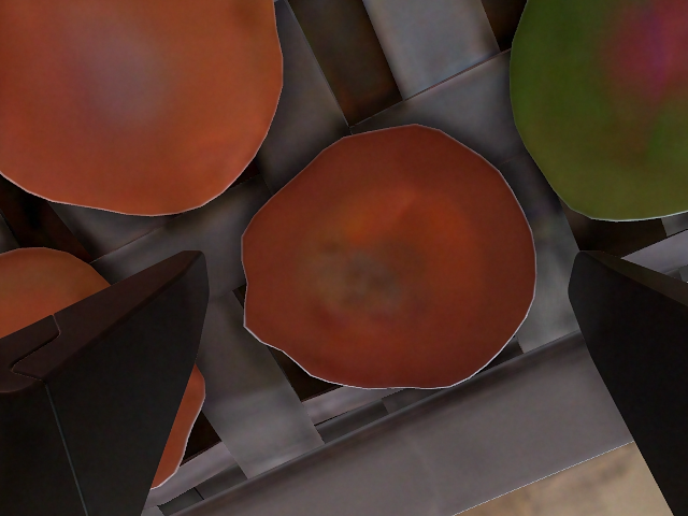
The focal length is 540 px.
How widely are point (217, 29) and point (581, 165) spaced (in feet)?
0.236

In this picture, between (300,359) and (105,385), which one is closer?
(105,385)

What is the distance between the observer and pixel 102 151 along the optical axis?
0.103m

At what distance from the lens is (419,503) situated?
0.420 feet

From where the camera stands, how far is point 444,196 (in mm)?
107

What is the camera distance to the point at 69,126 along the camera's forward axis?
0.333 ft

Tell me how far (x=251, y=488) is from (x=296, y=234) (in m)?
0.064

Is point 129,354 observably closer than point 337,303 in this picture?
Yes

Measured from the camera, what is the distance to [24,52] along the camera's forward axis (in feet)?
0.320

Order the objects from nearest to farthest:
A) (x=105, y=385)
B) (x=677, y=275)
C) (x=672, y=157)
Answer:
(x=105, y=385)
(x=672, y=157)
(x=677, y=275)

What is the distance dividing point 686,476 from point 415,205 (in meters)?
0.063

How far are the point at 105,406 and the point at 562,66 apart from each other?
95mm

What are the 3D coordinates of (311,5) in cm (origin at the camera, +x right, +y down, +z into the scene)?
(-0.7, -5.2, 11.1)

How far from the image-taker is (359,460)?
0.124 metres

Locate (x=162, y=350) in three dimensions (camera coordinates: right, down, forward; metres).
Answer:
(-0.028, 0.015, 0.085)

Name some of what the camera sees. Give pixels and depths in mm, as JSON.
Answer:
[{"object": "orange cracker", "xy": [388, 304], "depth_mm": 115}]

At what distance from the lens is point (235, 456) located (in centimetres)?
13.3

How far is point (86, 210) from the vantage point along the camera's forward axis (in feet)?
0.375
